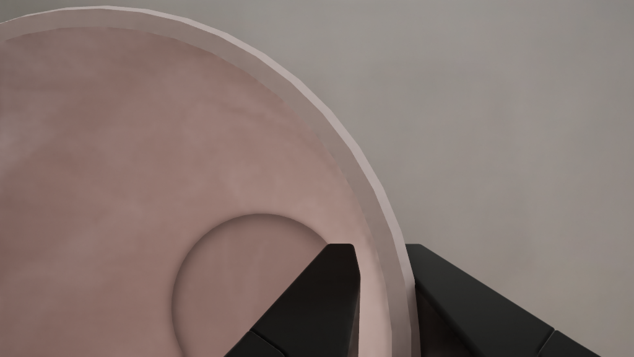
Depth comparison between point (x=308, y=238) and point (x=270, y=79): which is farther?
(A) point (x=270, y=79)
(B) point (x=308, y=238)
(B)
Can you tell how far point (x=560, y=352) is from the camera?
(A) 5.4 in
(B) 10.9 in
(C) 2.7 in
(C)
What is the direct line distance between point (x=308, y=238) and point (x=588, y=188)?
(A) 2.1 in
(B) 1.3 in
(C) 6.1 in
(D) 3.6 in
(D)
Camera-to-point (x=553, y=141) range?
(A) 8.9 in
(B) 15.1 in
(A)
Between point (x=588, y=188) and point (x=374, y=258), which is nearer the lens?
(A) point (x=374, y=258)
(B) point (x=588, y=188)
(A)
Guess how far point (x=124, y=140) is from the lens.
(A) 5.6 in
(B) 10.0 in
(A)
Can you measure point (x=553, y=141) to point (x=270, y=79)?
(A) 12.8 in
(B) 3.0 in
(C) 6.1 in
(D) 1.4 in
(C)
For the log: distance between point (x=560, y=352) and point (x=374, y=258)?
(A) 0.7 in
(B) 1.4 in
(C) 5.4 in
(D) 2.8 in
(B)
